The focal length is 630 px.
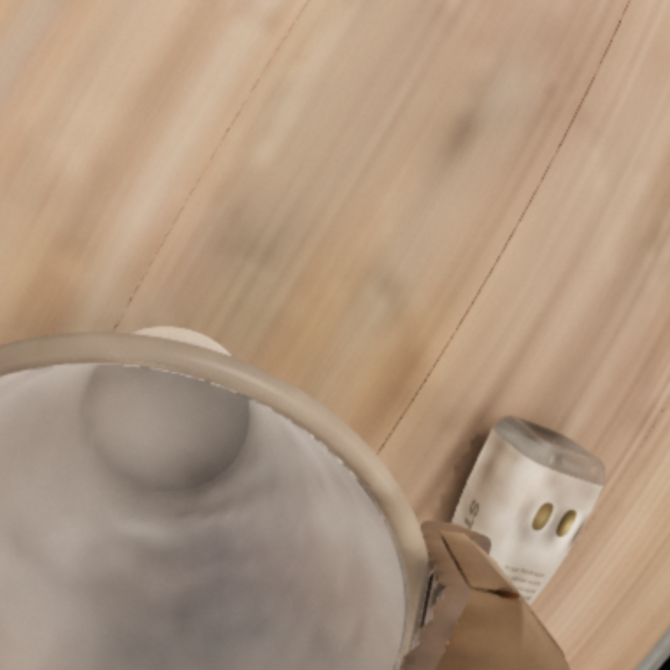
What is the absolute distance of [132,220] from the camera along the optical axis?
0.277m

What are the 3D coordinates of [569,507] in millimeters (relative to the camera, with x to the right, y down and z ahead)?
(118, 82, 287)

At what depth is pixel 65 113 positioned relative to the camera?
26.1cm

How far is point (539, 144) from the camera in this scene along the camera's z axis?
1.014 ft

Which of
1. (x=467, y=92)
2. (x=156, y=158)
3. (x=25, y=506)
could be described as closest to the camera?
(x=25, y=506)

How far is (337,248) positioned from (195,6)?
136 mm

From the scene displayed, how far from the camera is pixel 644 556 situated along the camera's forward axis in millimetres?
380

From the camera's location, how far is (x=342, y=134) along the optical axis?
0.948 ft

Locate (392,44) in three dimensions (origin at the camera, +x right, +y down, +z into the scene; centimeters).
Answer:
(3.2, -14.1, 28.5)

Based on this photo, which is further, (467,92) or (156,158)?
(467,92)

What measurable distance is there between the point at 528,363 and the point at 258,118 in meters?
0.189

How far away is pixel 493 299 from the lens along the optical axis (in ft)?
1.049

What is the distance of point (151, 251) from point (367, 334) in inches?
4.41

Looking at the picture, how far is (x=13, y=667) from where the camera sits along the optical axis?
115mm

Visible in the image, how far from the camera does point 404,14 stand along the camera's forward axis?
283 millimetres

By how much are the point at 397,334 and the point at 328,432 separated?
22.9 cm

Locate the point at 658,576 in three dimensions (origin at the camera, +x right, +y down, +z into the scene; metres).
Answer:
(0.239, 0.165, 0.388)

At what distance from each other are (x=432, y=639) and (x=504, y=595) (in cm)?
1.6

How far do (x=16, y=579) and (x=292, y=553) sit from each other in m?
0.071

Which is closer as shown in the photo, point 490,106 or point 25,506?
point 25,506

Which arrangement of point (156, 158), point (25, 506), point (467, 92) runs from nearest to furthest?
point (25, 506)
point (156, 158)
point (467, 92)

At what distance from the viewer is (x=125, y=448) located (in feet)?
0.681
